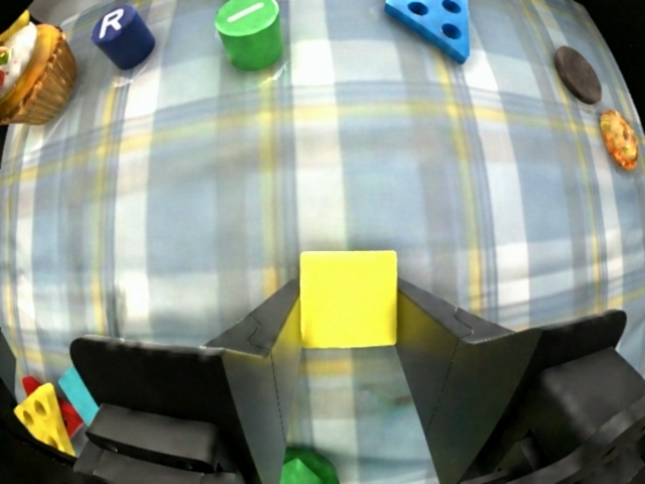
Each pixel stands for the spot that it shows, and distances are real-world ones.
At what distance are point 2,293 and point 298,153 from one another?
210 mm

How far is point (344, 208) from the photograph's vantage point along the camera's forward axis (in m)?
0.12

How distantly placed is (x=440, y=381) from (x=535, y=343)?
0.113ft

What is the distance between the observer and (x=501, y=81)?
0.433 feet

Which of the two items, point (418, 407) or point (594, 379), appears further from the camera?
point (418, 407)

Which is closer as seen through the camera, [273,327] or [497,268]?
[273,327]

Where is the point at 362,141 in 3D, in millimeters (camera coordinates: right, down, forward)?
(17, -44, 127)

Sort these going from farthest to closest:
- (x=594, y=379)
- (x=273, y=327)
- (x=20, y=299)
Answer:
(x=20, y=299)
(x=273, y=327)
(x=594, y=379)

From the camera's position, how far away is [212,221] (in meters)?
0.12

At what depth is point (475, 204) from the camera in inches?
4.97

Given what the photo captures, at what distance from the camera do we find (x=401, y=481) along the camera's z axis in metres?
0.12

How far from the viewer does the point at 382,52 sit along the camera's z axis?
13.1cm

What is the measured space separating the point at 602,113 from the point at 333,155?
0.651 ft

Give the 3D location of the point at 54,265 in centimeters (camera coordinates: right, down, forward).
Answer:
(-14.5, 1.3, 12.0)

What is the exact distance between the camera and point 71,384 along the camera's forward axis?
0.284ft

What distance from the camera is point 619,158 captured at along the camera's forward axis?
127 millimetres

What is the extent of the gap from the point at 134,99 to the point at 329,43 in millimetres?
106
